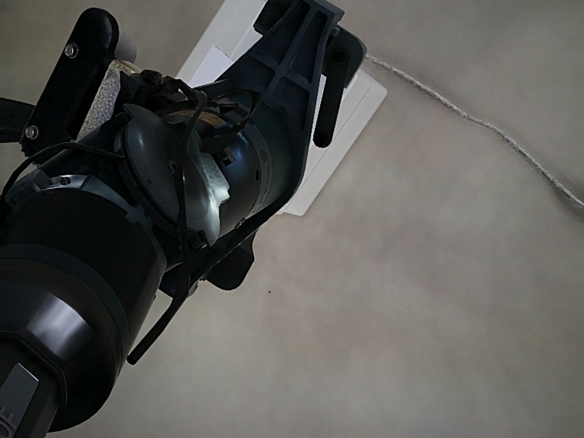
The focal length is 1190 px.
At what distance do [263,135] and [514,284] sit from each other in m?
0.16

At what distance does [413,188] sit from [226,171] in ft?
0.61

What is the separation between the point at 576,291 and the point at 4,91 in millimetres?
453

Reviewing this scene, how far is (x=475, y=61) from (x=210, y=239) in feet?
0.84

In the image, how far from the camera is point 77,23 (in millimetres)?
548

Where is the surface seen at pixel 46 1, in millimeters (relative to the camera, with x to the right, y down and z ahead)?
(-173, -153, 838)

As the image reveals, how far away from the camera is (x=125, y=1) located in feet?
2.60

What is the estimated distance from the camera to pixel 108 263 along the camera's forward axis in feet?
1.20

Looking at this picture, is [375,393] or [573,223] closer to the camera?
[573,223]

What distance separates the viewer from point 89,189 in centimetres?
39.7

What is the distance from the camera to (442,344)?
0.61m

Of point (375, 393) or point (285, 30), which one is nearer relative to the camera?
point (285, 30)

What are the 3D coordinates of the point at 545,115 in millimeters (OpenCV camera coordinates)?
(129, -52, 604)

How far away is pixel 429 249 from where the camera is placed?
2.061 feet

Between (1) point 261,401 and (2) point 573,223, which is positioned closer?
(2) point 573,223

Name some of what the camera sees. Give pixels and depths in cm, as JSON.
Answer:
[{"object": "grey cable", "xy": [533, 162], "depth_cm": 60.0}]

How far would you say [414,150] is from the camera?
2.113ft

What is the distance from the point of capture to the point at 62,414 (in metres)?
0.35
